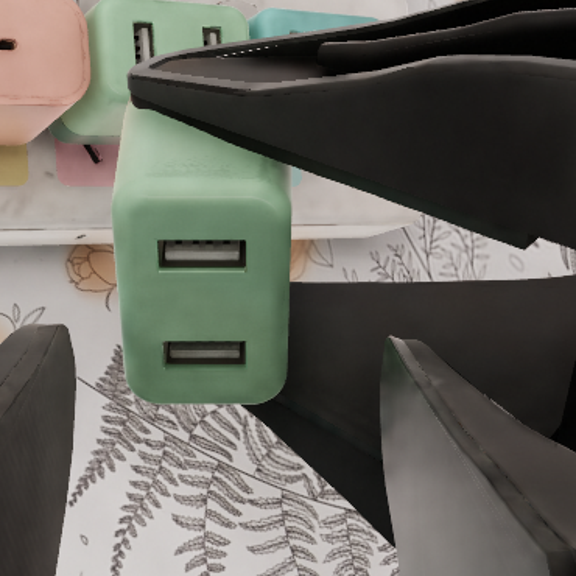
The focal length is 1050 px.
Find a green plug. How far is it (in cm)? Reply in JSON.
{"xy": [182, 302], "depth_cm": 15.5}
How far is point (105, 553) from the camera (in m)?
0.314
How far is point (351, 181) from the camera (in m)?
0.142
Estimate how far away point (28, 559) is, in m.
0.121
